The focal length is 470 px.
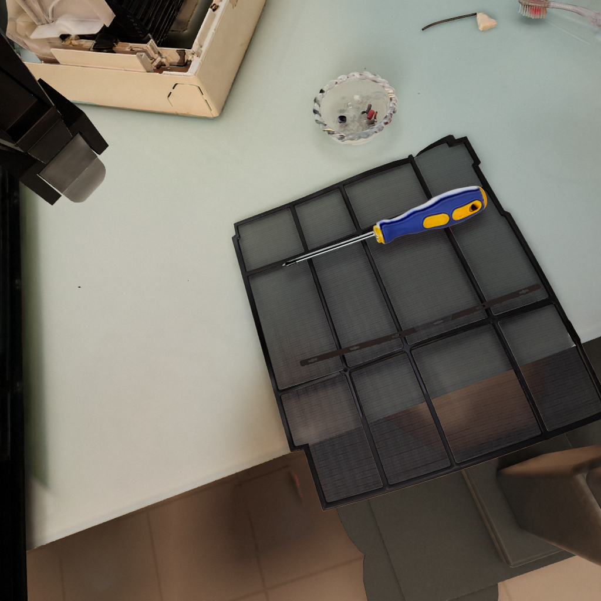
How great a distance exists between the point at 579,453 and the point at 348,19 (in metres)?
0.65

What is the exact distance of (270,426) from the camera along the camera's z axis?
43.9 cm

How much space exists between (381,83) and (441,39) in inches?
4.71

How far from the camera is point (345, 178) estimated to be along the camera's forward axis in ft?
1.69

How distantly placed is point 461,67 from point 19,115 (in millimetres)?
501

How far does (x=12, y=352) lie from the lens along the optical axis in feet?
1.69

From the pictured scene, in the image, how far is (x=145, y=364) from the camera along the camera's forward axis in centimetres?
48.8

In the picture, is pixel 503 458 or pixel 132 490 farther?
pixel 503 458

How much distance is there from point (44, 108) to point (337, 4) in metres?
0.55

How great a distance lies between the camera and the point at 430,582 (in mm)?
989

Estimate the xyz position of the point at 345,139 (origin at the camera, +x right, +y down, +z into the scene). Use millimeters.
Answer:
(47, -168, 491)

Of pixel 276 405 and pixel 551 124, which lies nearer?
pixel 276 405

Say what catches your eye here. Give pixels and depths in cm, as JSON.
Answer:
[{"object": "clear bowl", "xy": [330, 97], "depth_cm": 52.6}, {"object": "thin dark strip", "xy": [387, 338], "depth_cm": 42.1}, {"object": "small beige-orange chunk", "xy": [488, 24], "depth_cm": 53.7}]

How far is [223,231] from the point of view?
1.720 ft

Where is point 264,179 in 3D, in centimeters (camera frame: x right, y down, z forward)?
(-4.1, -13.9, 53.7)

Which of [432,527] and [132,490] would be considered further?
[432,527]

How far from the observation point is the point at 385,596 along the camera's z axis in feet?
3.28

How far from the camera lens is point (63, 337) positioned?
521 millimetres
